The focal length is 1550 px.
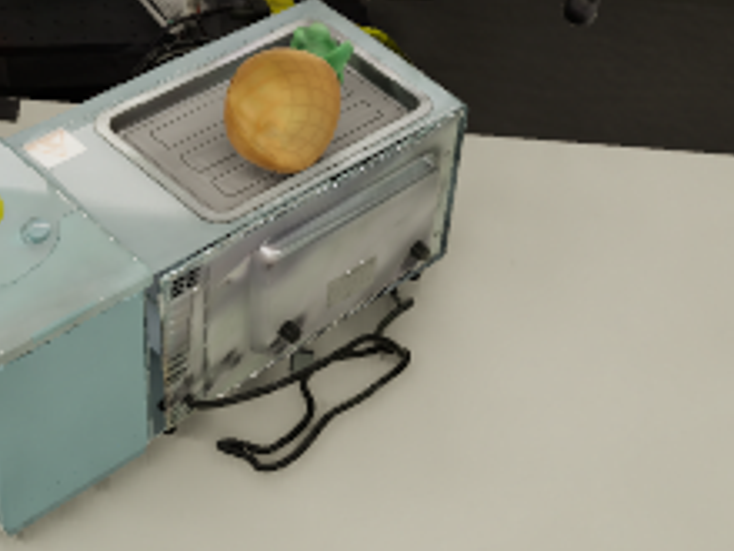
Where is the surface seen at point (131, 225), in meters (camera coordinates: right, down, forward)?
(-0.164, -0.034, 1.122)

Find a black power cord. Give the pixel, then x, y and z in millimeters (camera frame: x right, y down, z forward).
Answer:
[241,449], at (-98, 138, 1243)

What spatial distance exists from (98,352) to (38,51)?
2.055 ft

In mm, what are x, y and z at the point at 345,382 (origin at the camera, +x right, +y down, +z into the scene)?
(-18, 89, 1304)

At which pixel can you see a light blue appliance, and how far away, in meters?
[11, 302], 1.055 meters

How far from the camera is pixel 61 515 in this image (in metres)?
1.189

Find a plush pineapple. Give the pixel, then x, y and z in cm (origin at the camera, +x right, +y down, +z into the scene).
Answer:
(275, 108), at (-6.4, -11.8, 112.7)

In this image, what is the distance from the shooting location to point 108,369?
1115 millimetres

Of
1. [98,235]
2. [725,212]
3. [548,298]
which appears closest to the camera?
[98,235]

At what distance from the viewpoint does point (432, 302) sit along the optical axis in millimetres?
1378

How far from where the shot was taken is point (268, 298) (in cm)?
118.5

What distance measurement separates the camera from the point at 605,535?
1.213 metres

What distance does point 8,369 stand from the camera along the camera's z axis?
103.6cm

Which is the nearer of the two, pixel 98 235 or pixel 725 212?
pixel 98 235

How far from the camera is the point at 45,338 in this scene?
1046 millimetres

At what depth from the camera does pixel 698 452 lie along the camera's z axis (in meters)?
1.281

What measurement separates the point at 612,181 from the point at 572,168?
0.136ft

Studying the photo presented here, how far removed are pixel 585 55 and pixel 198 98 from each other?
179.8 cm

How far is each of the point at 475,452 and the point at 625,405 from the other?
0.145m
